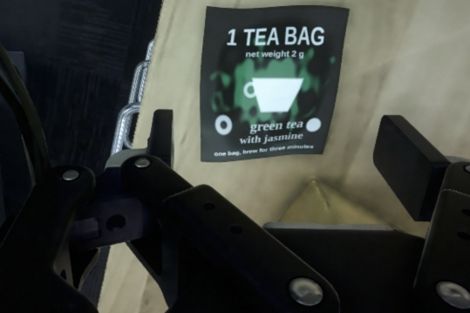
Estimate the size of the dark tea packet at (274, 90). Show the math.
Actual size: about 7.2 cm
Opposite edges: (274, 7), (274, 156)
Size in the image = 156 - 7 = 149 px
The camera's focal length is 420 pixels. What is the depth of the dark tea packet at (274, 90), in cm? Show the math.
Distance from the camera = focal length * actual size / size in the image = 420 * 7.2 / 149 = 20.3 cm
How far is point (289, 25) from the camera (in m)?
0.186
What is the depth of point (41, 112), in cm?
112.8
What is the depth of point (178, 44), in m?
0.190
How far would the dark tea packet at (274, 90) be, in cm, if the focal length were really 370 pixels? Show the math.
Distance from the camera = focal length * actual size / size in the image = 370 * 7.2 / 149 = 17.9 cm
